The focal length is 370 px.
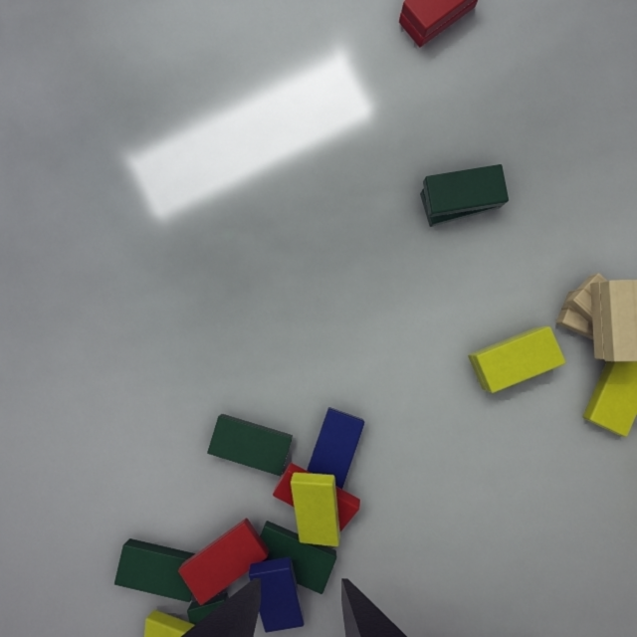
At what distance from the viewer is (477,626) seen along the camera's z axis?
198mm

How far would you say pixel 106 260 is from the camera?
215 mm

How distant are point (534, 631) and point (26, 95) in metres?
0.424

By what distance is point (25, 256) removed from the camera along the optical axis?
8.53 inches

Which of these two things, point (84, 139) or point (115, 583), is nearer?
point (115, 583)

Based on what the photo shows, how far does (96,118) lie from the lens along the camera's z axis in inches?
8.71

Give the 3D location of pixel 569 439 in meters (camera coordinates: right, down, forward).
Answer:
(0.139, 0.067, 0.203)

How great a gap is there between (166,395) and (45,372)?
72 millimetres

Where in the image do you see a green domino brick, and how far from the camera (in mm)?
[244, 451], 199 mm

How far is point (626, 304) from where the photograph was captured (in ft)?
0.586

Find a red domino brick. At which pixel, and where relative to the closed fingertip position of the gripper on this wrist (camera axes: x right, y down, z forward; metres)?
(205,569), offset (-0.051, 0.019, 0.039)

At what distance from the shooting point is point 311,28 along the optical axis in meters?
0.222

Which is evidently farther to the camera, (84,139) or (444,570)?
(84,139)

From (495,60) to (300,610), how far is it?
32.7cm

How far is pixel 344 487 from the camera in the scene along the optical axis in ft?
0.670

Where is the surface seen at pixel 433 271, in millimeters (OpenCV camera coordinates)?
(66, -27, 211)

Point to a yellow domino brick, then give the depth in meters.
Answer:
(526, 356), 0.192 meters

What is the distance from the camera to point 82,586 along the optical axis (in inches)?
8.02

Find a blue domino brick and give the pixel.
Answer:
[287,611]

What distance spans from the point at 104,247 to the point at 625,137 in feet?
1.022
